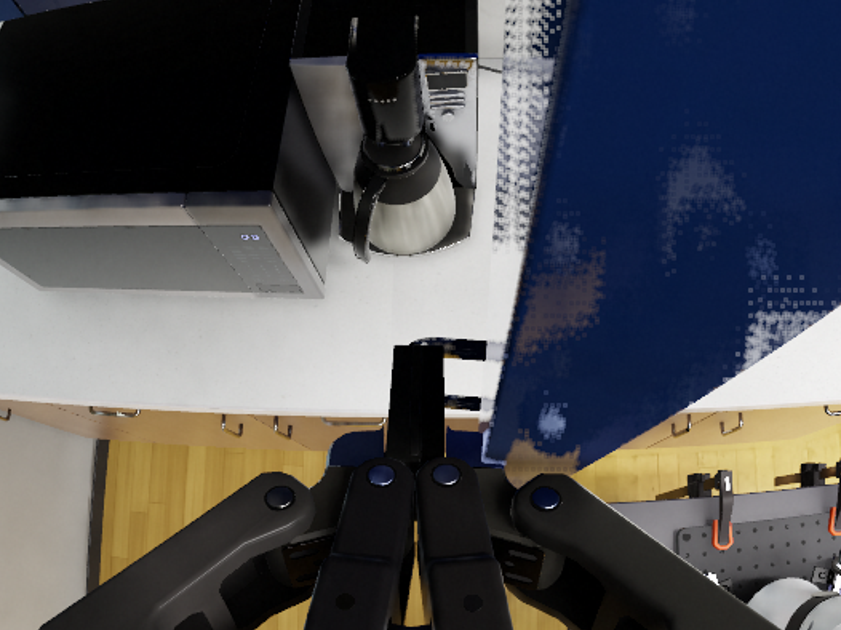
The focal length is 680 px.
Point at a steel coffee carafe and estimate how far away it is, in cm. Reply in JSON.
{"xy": [411, 221], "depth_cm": 94.2}
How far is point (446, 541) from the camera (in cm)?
11.0
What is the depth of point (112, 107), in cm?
77.1
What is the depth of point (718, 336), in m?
0.044
